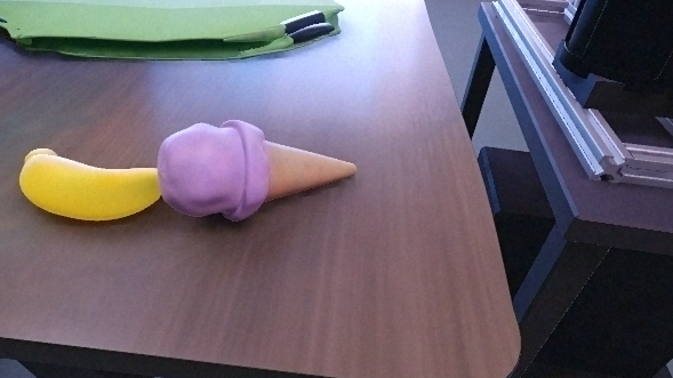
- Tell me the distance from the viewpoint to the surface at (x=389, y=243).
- 7.0 inches
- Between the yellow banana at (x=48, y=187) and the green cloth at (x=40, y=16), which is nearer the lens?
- The yellow banana
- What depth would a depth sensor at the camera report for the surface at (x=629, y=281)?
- 24.2 inches
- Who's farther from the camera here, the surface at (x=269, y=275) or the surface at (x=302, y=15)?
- The surface at (x=302, y=15)
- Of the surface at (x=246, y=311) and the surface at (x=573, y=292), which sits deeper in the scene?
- The surface at (x=573, y=292)
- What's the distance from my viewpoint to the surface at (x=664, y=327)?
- 26.1 inches
